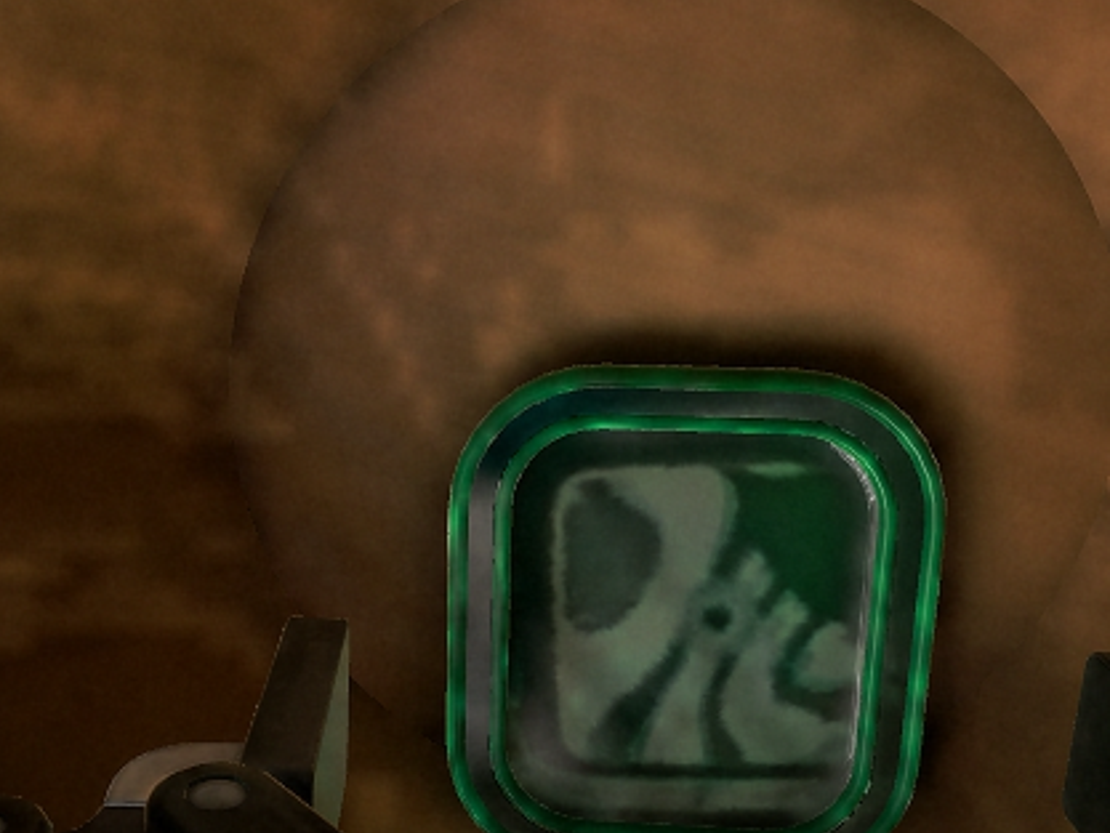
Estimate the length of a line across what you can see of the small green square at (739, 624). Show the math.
Actual span ≈ 7.7 cm
Opposite edges: (447, 624), (933, 624)
Apparent span = 933 − 447 = 486 px
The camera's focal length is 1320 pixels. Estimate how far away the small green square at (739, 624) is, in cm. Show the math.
Distance = focal length × actual span ÷ apparent span = 1320 × 7.7 ÷ 486 = 20.9 cm
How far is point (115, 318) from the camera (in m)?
0.202
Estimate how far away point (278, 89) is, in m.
0.200
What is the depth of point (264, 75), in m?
0.197
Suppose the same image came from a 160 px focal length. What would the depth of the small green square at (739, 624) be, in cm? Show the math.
Distance = focal length × actual span ÷ apparent span = 160 × 7.7 ÷ 486 = 2.5 cm
